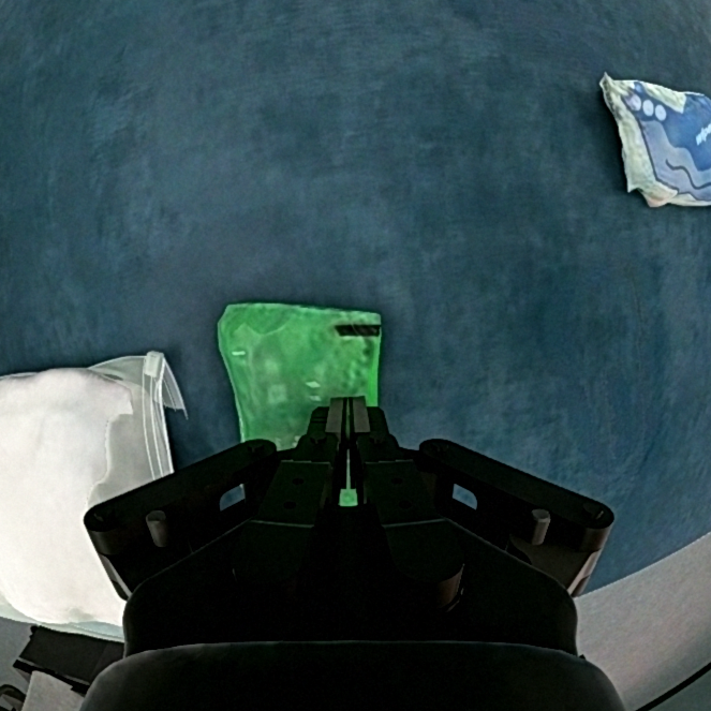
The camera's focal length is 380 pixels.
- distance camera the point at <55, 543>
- 148 mm
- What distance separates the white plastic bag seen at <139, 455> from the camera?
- 143 mm
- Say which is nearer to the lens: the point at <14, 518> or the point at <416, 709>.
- the point at <416, 709>
